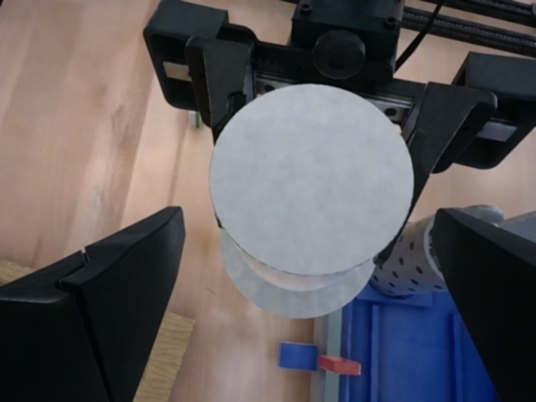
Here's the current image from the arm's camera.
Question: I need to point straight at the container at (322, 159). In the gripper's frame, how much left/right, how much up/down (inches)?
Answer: right 0.1; up 0.7

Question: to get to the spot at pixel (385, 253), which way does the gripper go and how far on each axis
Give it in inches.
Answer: right 1.2; down 1.0; forward 1.0

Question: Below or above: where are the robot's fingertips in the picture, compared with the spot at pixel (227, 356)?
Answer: above

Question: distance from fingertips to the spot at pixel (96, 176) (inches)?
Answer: 14.0

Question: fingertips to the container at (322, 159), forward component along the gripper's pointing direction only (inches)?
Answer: 0.3

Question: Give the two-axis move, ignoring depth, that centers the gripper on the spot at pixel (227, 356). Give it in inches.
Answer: left 2.4; down 9.9

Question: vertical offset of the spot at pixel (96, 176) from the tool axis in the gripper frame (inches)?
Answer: down 4.1

